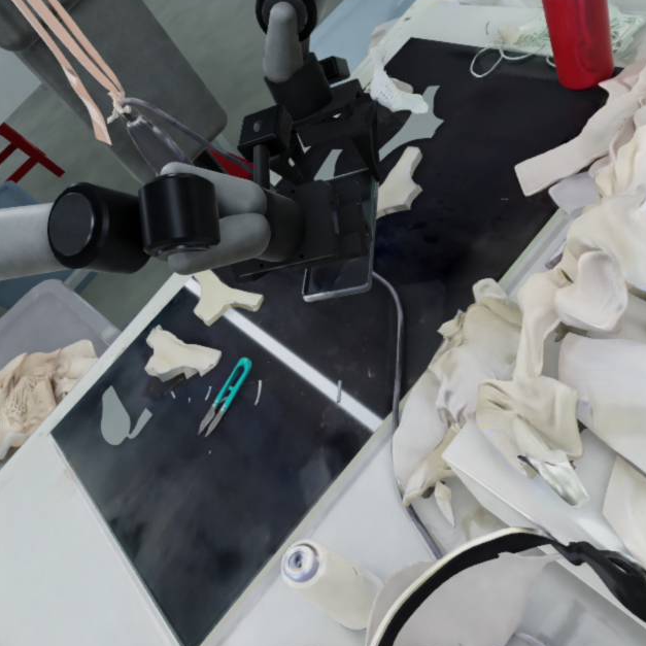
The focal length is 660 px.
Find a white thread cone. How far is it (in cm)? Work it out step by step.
Position in the image: (351, 584)
Endpoints: (317, 606), (346, 557)
Apparent size = √((346 − 317)² + (606 − 557)²) = 57 px
Actual size ≈ 4.4 cm
Depth = focal length × actual size ÷ apparent size = 660 × 4.4 ÷ 57 = 50.9 cm
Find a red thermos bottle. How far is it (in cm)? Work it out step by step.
Position in the image: (579, 52)
Endpoints: (543, 8), (607, 5)
Apparent size = √((607 − 543)² + (8 − 5)²) = 64 px
Actual size ≈ 6.6 cm
Depth = focal length × actual size ÷ apparent size = 660 × 6.6 ÷ 64 = 68.1 cm
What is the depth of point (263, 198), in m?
0.517
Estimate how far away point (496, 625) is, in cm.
49.9
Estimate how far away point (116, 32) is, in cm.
86.6
